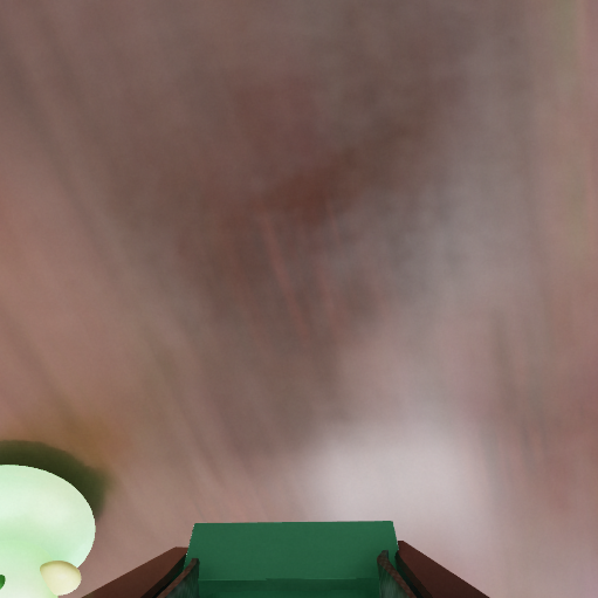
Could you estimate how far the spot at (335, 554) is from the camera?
I'd say 68 mm.
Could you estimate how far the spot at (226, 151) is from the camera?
I'd say 111 mm.
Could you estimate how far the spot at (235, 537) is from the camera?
I'd say 71 mm.
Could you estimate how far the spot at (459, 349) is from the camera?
I'd say 132 mm.
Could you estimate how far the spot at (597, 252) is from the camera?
I'd say 120 mm.
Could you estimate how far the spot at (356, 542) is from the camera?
I'd say 70 mm.
